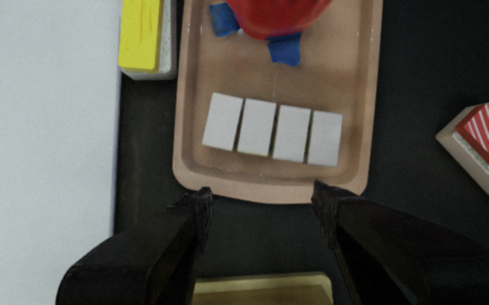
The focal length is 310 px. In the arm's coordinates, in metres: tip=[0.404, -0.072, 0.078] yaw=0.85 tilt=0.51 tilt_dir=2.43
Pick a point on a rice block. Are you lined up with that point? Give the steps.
Rice block: at (170, 14)
Going straight down, the gripper lands at: (253, 176)
Offset right in the picture ~ -0.059 m
Offset up in the picture ~ 0.120 m
Picture right, in the arm's axes = (cos(yaw), sin(yaw)) = (cos(0.85), sin(0.85)) = (0.660, 0.751)
Picture up, in the arm's axes = (-sin(yaw), cos(yaw)) = (-0.751, 0.660)
Move = offset right * picture right + offset up * picture up = -0.059 * (0.660, 0.751) + 0.120 * (-0.751, 0.660) = (-0.129, 0.035) m
New position = tip + move = (0.404, -0.072) + (-0.129, 0.035) = (0.275, -0.037) m
Distance to move = sqrt((-0.129)**2 + 0.035**2) = 0.134 m
Lined up (within 0.02 m)? 0.134 >= 0.02, so no
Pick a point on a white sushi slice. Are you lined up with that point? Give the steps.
White sushi slice: at (262, 111)
Going straight down, the gripper lands at: (253, 176)
Offset right in the picture ~ 0.006 m
Offset up in the picture ~ 0.045 m
Picture right, in the arm's axes = (cos(yaw), sin(yaw)) = (cos(0.85), sin(0.85)) = (0.660, 0.751)
Picture up, in the arm's axes = (-sin(yaw), cos(yaw)) = (-0.751, 0.660)
Move = offset right * picture right + offset up * picture up = 0.006 * (0.660, 0.751) + 0.045 * (-0.751, 0.660) = (-0.030, 0.034) m
New position = tip + move = (0.404, -0.072) + (-0.030, 0.034) = (0.374, -0.038) m
Distance to move = sqrt((-0.030)**2 + 0.034**2) = 0.045 m
Lined up (within 0.02 m)? 0.045 >= 0.02, so no
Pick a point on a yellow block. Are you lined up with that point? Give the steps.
Yellow block: at (147, 13)
Going straight down, the gripper lands at: (253, 176)
Offset right in the picture ~ -0.072 m
Offset up in the picture ~ 0.117 m
Picture right, in the arm's axes = (cos(yaw), sin(yaw)) = (cos(0.85), sin(0.85)) = (0.660, 0.751)
Picture up, in the arm's axes = (-sin(yaw), cos(yaw)) = (-0.751, 0.660)
Move = offset right * picture right + offset up * picture up = -0.072 * (0.660, 0.751) + 0.117 * (-0.751, 0.660) = (-0.135, 0.023) m
New position = tip + move = (0.404, -0.072) + (-0.135, 0.023) = (0.269, -0.049) m
Distance to move = sqrt((-0.135)**2 + 0.023**2) = 0.137 m
Lined up (within 0.02 m)? 0.137 >= 0.02, so no
